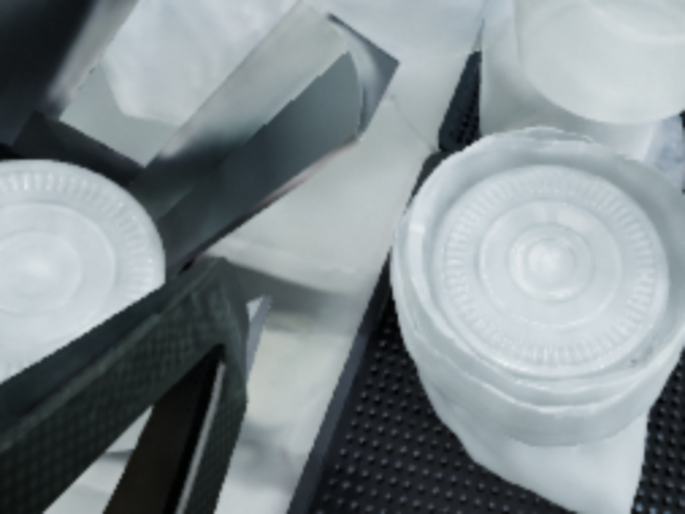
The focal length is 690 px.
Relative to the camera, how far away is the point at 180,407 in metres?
0.11

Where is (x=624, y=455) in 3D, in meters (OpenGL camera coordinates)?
(0.116, -0.080, -0.275)

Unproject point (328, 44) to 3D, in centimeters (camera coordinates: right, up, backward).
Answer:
(-0.1, 6.8, -22.4)

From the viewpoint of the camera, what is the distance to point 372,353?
363 millimetres

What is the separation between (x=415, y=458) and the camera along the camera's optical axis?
1.092 ft

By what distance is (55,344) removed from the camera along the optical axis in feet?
1.08

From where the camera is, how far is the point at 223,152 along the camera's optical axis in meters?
0.30

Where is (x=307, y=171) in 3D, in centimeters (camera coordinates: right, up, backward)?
(-0.7, 3.0, -24.0)

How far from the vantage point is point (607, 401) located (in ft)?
0.75

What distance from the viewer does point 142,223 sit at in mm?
351

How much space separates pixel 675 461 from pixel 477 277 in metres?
0.14

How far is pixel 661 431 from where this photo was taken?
1.040ft

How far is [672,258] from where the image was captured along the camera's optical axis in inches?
10.13
